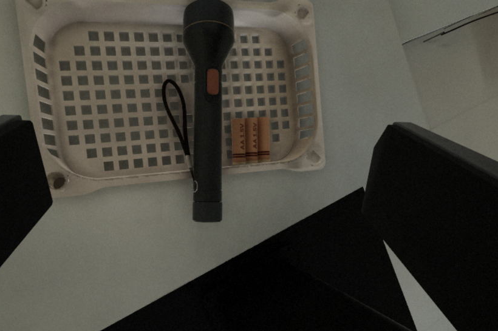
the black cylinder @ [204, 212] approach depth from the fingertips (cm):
15.2
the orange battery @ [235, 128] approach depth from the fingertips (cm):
23.8
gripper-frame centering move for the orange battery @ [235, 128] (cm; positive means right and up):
3.1, -7.0
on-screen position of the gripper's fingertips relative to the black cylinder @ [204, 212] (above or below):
above
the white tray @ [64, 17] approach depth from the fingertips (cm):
24.0
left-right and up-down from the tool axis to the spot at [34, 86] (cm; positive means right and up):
-14.2, -1.7
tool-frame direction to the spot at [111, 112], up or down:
down
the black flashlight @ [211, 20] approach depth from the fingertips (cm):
23.3
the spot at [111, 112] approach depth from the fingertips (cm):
22.2
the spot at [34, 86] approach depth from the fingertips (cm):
18.9
